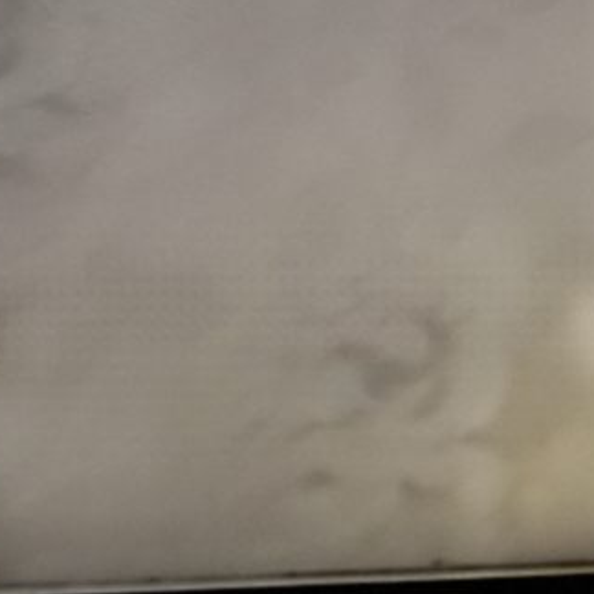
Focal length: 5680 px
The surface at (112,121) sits 2.02 m from the camera.
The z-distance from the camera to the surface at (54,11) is 2.00 m.
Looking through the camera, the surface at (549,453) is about 2.07 m away.
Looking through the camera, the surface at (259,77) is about 2.01 m away.
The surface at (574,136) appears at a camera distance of 2.02 m.
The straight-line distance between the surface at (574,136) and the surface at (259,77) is 0.11 m.
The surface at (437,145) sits 2.02 m from the camera.
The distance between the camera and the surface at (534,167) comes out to 2.02 m.
